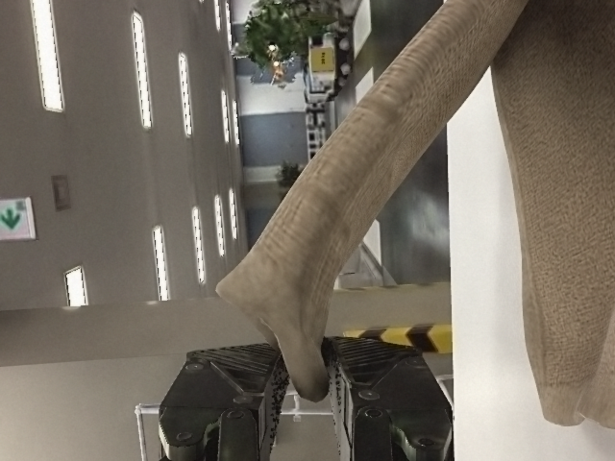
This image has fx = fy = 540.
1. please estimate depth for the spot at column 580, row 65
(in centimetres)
23.7
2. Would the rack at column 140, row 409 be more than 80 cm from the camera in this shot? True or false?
True
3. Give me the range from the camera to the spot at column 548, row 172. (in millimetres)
273
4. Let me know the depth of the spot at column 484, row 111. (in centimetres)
38.8
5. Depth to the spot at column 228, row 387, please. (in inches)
5.6
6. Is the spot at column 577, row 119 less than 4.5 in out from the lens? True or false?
False
